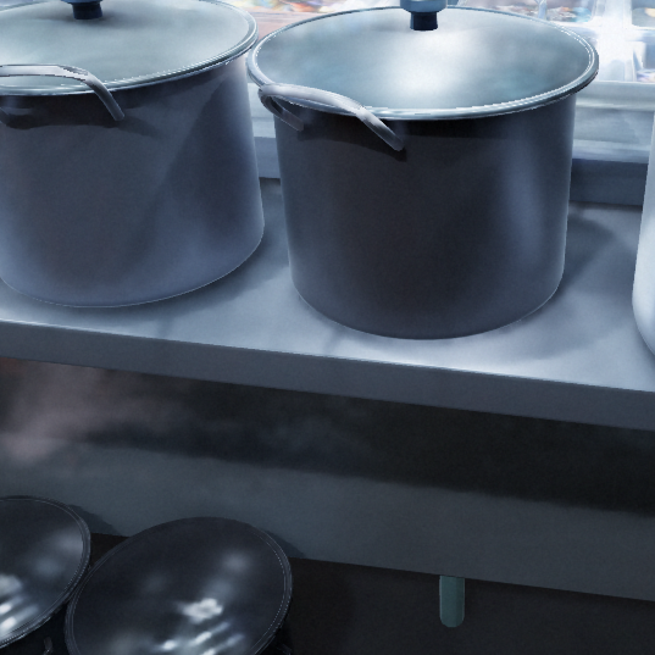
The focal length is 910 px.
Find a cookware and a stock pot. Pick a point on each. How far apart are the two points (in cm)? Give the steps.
Cookware: pixel (370, 64), depth ≈ 66.7 cm
Stock pot: pixel (157, 227), depth ≈ 75.1 cm
Gap in the image plane ≈ 21.7 cm
Depth gap = 75.1 - 66.7 = 8.4 cm
Total distance = √(gap in the image plane² + depth gap²) = √(21.7² + 8.4²) = 23.3 cm
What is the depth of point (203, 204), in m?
0.771
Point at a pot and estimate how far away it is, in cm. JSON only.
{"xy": [277, 644], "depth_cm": 117.7}
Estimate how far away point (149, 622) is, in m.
1.123
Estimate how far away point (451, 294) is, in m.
0.711
